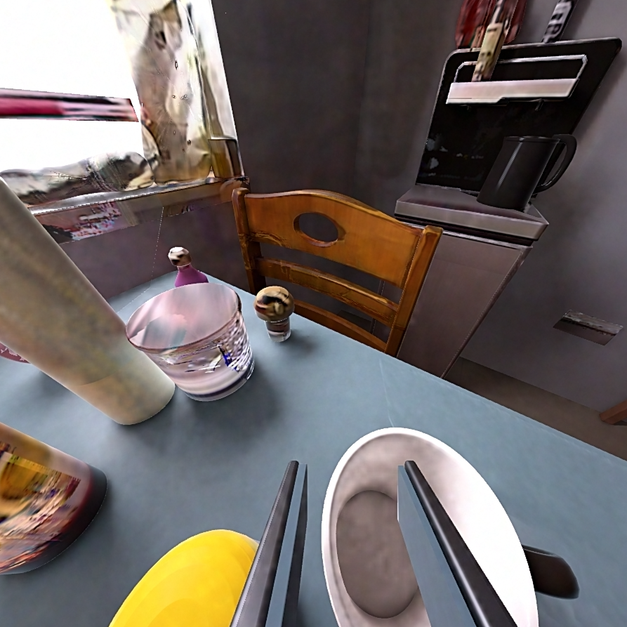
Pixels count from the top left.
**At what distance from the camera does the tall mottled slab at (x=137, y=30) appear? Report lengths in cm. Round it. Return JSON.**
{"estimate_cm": 36}

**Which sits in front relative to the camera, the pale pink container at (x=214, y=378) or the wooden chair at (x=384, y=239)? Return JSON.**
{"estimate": "pale pink container"}

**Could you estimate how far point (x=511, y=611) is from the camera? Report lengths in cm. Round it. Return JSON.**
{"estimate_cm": 7}

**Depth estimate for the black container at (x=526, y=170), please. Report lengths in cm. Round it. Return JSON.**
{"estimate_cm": 50}

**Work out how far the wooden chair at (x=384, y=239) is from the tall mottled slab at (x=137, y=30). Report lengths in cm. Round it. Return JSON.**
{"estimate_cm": 50}

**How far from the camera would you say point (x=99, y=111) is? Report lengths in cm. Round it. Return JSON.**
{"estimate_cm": 33}

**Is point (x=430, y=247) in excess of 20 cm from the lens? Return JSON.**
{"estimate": true}

